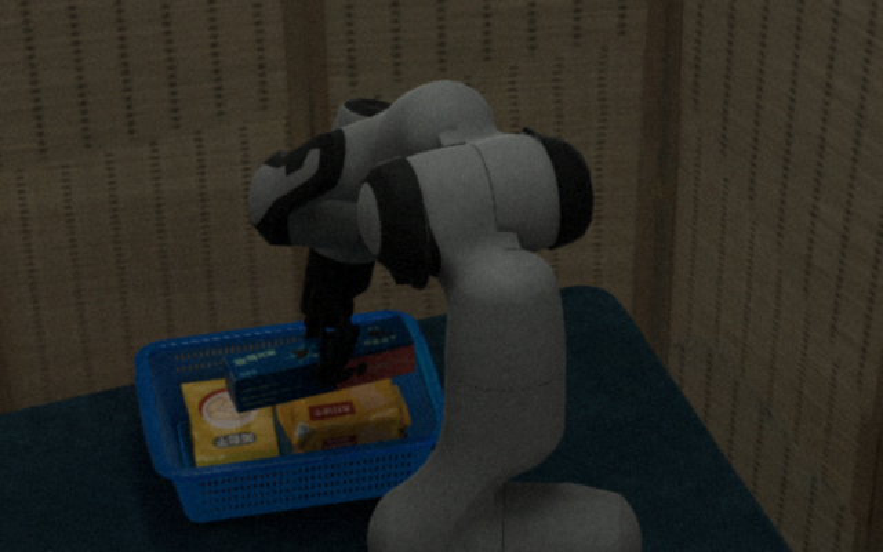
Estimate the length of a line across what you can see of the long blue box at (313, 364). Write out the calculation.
True size ≈ 22.0 cm
Edge pixels: (226, 386), (413, 341)
Size in the image = √((413 - 226)² + (386 - 341)²) = 192 px
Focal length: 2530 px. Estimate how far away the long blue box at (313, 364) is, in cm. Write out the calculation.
Distance = focal length × true size / size in the image = 2530 × 22.0 / 192 = 289.9 cm
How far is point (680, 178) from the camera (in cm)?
372.5
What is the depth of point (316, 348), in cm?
289.0
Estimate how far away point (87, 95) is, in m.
3.558
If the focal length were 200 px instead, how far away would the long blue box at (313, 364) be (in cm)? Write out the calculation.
Distance = focal length × true size / size in the image = 200 × 22.0 / 192 = 22.9 cm
